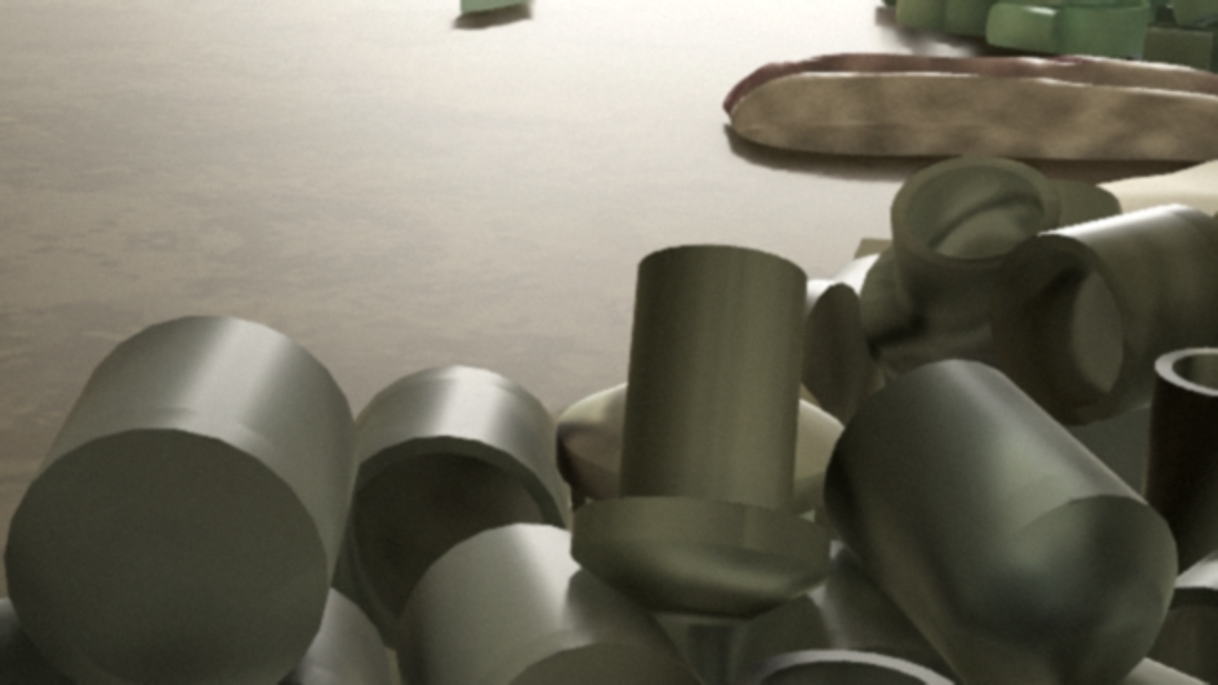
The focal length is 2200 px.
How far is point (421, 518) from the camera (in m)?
0.395
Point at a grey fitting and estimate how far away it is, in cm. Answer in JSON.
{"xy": [716, 541], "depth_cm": 29.4}
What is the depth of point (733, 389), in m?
0.307
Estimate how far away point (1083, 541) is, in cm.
29.4
